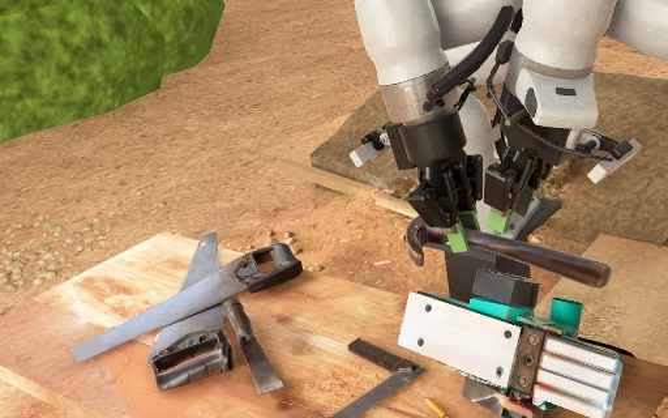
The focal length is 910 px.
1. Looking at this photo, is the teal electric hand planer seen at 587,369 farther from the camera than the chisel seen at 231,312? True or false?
False.
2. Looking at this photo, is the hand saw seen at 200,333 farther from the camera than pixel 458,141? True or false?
True.
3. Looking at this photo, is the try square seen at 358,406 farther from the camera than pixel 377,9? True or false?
True.
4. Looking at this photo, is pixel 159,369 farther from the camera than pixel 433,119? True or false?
True.
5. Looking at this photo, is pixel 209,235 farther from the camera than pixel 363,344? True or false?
True.
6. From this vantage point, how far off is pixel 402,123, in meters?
Approx. 1.11 m.
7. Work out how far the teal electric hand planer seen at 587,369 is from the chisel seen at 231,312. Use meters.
Approx. 0.63 m.
